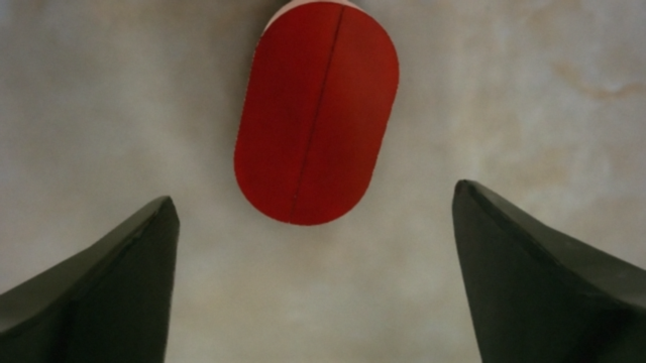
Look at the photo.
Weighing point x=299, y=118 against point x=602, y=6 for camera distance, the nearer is point x=299, y=118.
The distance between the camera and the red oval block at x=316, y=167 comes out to 16.6 cm.
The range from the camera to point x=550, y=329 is 9.3 cm.
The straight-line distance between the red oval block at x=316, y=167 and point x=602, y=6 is 10.6 cm.
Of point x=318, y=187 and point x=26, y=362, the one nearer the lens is point x=26, y=362.
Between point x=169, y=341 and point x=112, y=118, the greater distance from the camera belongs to point x=169, y=341.
